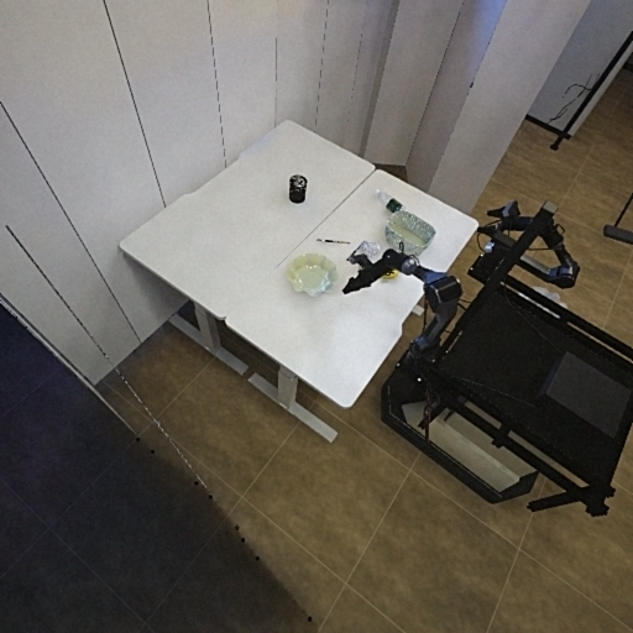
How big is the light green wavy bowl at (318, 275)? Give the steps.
True size ≈ 20.4 cm
Edge pixels: (289, 266), (335, 281)
Apparent size = √((335 - 289)² + (281 - 266)²) = 48 px
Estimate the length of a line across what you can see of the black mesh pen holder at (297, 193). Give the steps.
True size ≈ 13.4 cm
Edge pixels: (298, 174), (298, 203)
Apparent size = 203 - 174 = 29 px
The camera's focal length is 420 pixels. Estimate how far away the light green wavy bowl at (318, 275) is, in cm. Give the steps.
Distance from the camera = focal length × true size / apparent size = 420 × 20.4 / 48 = 178.5 cm
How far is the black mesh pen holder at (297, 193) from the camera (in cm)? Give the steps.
Distance from the camera = focal length × true size / apparent size = 420 × 13.4 / 29 = 194.1 cm
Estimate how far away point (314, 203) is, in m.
2.026
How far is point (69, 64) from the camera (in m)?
1.238
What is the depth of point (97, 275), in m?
1.788
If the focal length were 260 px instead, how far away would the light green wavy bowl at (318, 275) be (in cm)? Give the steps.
Distance from the camera = focal length × true size / apparent size = 260 × 20.4 / 48 = 110.5 cm
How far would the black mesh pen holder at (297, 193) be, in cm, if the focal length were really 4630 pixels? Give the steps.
Distance from the camera = focal length × true size / apparent size = 4630 × 13.4 / 29 = 2139.4 cm
